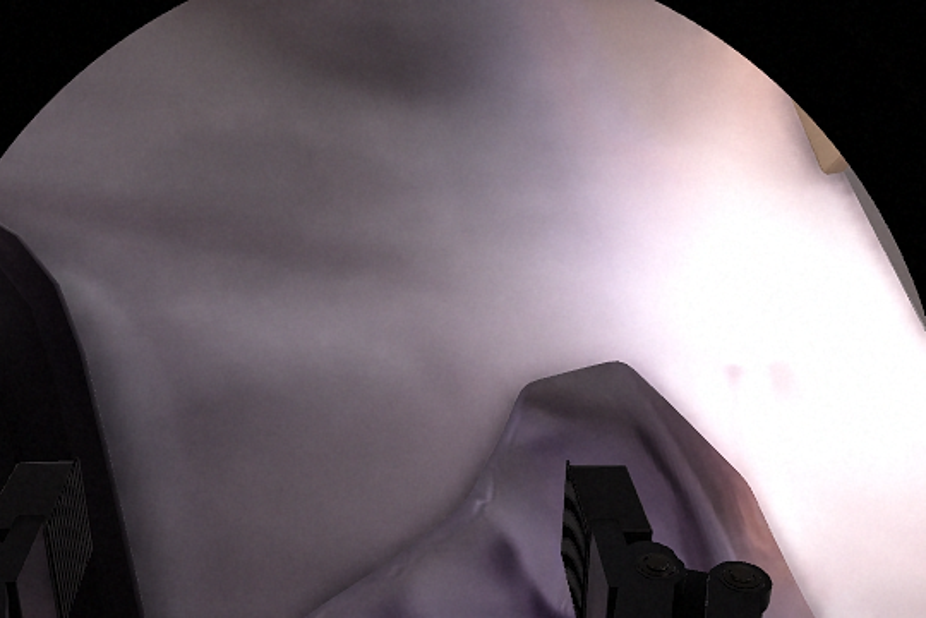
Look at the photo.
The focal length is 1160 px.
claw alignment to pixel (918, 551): Right: 17.8 centimeters; down: 12.3 centimeters.
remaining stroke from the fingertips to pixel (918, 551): 15.1 centimeters.
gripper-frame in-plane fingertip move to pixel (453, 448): Right: 3.2 centimeters; down: 9.3 centimeters.
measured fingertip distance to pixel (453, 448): 19.0 centimeters.
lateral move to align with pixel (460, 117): Right: 3.7 centimeters.
